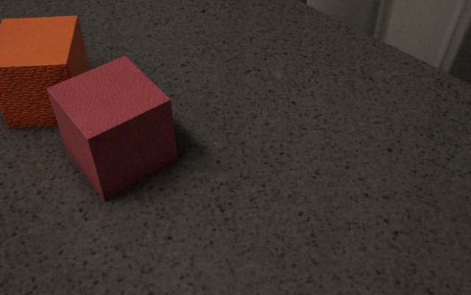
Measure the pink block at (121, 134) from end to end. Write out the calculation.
True size ≈ 8.4 cm
Edges: (94, 68), (141, 180)
Size in pixels = √((141 − 94)² + (180 − 68)²) = 121 px
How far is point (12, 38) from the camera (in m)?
0.400
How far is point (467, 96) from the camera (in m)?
0.447
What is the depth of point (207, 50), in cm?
49.1
